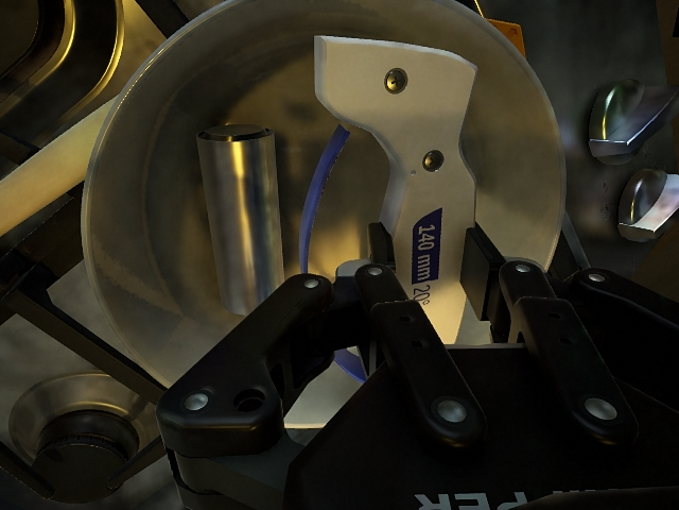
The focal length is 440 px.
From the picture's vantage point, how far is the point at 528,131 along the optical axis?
0.559 ft

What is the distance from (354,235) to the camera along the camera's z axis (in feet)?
0.748

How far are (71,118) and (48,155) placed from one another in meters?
0.089

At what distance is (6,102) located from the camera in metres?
0.235

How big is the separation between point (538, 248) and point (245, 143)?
0.129 metres

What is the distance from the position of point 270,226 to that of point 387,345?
0.107 metres

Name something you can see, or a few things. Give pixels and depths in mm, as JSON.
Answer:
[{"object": "range knob", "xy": [638, 198], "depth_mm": 291}, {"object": "silver metal cylinder", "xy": [240, 199], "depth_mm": 175}]

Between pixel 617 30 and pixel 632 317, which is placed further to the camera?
pixel 617 30

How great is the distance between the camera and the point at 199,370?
0.091 meters

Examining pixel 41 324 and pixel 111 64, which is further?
pixel 111 64

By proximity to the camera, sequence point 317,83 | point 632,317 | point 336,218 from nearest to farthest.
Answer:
point 632,317 → point 317,83 → point 336,218

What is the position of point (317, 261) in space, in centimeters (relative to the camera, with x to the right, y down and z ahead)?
(-1.1, 0.4, 23.0)

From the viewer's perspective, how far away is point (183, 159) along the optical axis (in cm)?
19.0

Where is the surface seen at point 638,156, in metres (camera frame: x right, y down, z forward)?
(0.207, -0.068, 0.304)

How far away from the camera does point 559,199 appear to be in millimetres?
172

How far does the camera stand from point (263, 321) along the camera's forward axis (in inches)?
4.17

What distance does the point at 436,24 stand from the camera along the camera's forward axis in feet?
0.495

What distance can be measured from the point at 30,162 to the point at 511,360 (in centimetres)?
20.0
